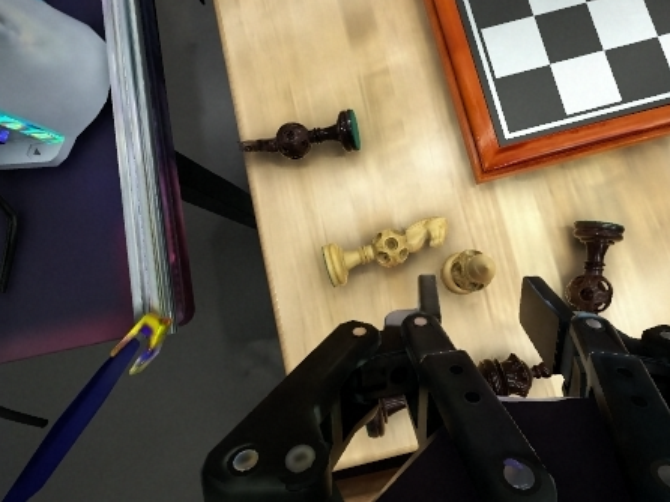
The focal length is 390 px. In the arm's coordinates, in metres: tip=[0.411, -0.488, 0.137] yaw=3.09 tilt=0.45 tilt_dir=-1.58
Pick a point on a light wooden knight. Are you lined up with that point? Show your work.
Light wooden knight: at (397, 250)
Going straight down, the gripper lands at: (450, 291)
Offset right in the image ≈ -0.037 m
Offset up in the image ≈ 0.027 m
Image right, in the arm's axes = (cos(yaw), sin(yaw)) = (cos(3.09), sin(3.09)) = (-0.999, 0.052)
Image up, in the arm's axes = (-sin(yaw), cos(yaw)) = (-0.052, -0.999)
Move = offset right * image right + offset up * image up = -0.037 * (-0.999, 0.052) + 0.027 * (-0.052, -0.999) = (0.036, -0.029) m
New position = tip + move = (0.411, -0.488) + (0.036, -0.029) = (0.447, -0.517) m
Distance to move = sqrt(0.036^2 + (-0.029)^2) = 0.046 m
Lined up (within 0.02 m)? 0.046 >= 0.02, so no
